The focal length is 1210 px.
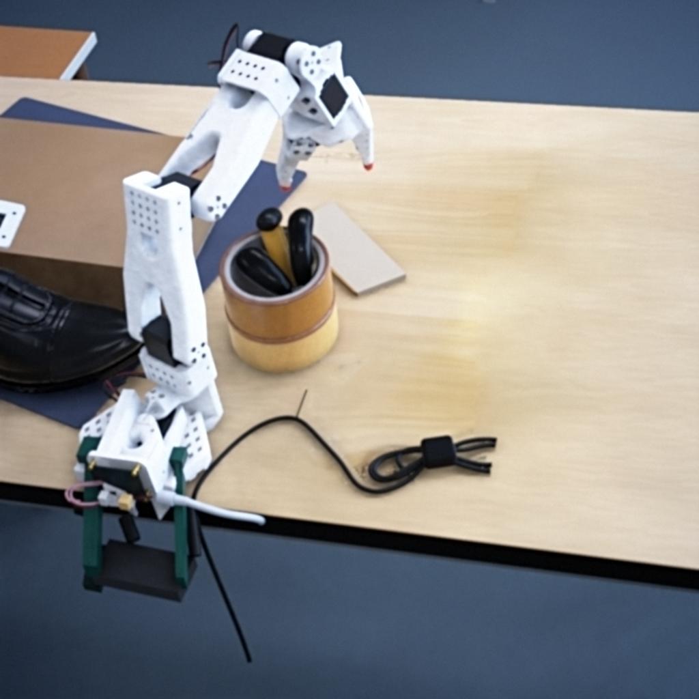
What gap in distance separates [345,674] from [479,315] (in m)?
0.766

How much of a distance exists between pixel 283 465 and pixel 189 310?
15.6 cm

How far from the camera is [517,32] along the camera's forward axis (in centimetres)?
282.9

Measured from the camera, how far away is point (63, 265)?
1.100 m

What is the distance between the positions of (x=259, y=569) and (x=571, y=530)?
964 mm

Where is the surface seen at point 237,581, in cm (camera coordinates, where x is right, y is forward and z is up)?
(-16.7, 178.8, -34.5)

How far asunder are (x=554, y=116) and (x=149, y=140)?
42.9cm

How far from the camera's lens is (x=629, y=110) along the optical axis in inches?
50.69

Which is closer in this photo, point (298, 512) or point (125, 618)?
point (298, 512)

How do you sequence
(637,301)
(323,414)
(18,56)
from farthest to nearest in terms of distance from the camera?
(18,56), (637,301), (323,414)

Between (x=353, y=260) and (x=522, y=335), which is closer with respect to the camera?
(x=522, y=335)

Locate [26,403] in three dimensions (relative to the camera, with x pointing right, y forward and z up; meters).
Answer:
(-0.279, 1.042, -0.046)

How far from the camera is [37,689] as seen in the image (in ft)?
5.531

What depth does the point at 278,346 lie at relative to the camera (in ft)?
3.362

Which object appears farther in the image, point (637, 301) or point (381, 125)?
point (381, 125)

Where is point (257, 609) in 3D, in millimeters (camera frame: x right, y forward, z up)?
(-133, 1750, -378)

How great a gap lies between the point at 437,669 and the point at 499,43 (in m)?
1.639

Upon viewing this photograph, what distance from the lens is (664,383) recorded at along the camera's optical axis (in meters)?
1.005

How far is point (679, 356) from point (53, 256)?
1.848 ft

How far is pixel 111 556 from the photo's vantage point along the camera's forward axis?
0.957 metres

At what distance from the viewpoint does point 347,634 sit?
5.609 feet

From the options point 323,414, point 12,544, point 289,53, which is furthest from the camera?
point 12,544

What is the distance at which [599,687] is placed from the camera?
1621 mm
